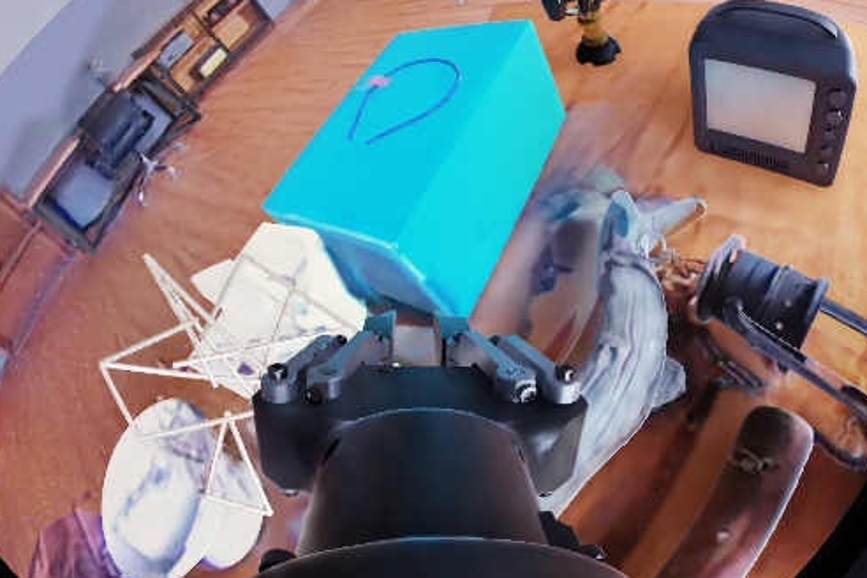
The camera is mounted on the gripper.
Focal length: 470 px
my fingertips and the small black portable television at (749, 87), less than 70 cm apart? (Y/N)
Y

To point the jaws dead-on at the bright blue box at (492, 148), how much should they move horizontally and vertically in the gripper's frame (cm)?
right: 8.6 cm / up: 9.7 cm

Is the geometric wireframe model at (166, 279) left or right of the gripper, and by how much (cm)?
left: 17.9 cm

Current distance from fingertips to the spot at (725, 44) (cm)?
39.9 cm

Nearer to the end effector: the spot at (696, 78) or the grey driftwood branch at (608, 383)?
the grey driftwood branch at (608, 383)

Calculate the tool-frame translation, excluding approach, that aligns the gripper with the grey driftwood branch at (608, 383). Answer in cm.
right: 14.4 cm / down: 7.3 cm

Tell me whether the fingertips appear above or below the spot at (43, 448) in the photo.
above

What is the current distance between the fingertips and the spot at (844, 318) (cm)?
39.6 cm

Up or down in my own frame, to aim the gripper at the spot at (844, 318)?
down

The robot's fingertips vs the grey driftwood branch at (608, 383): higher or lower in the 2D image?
higher

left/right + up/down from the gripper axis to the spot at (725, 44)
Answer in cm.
right: 30.3 cm / up: 21.2 cm

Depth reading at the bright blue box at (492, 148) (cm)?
47.1 cm

